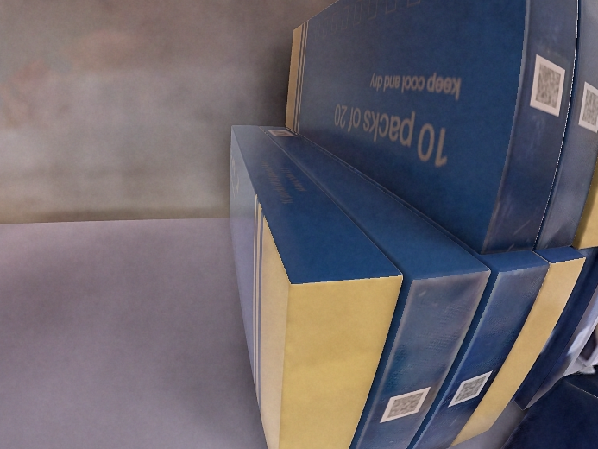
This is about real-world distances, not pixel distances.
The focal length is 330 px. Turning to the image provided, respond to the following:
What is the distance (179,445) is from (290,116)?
0.913ft

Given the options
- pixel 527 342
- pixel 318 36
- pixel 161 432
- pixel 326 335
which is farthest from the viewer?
pixel 318 36

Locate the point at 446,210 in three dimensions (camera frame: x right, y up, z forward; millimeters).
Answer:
(46, 5, 97)

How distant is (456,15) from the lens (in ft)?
0.269

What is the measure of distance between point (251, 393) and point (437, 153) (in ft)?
0.448

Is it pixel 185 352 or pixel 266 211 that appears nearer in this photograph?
pixel 266 211

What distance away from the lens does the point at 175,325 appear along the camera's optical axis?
0.190m

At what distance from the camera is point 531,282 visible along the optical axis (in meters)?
0.081

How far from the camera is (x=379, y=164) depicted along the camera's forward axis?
0.140 m

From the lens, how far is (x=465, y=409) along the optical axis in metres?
0.103

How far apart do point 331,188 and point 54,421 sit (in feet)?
0.557

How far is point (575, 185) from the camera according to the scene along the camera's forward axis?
83 mm

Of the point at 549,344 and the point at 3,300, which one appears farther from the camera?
the point at 3,300

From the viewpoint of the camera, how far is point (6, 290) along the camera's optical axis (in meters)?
0.187

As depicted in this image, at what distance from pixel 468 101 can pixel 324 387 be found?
9.0 centimetres

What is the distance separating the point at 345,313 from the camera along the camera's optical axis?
7.2 cm

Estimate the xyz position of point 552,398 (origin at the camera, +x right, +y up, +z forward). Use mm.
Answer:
(119, -82, 110)
